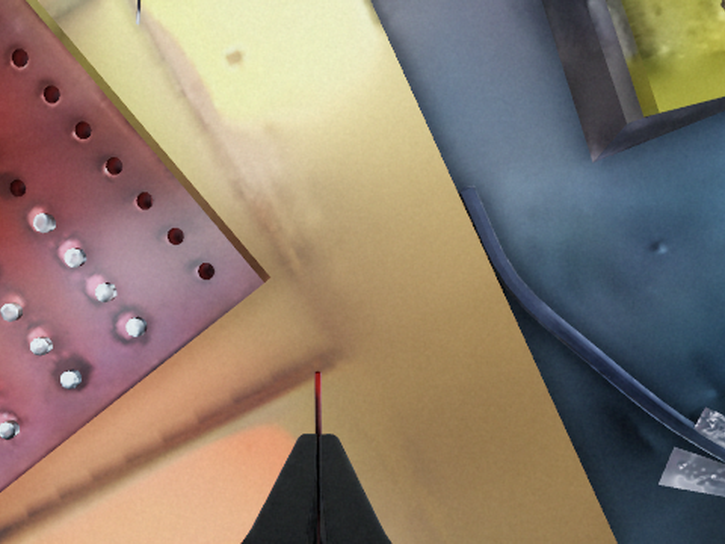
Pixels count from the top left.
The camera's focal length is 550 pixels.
Question: What side-to-side motion aligns the claw with the power cord?
a. 88 mm to the left
b. 88 mm to the right
Answer: b

Question: After going 52 mm forward, am I still short of the power cord?
a. Yes
b. No
Answer: a

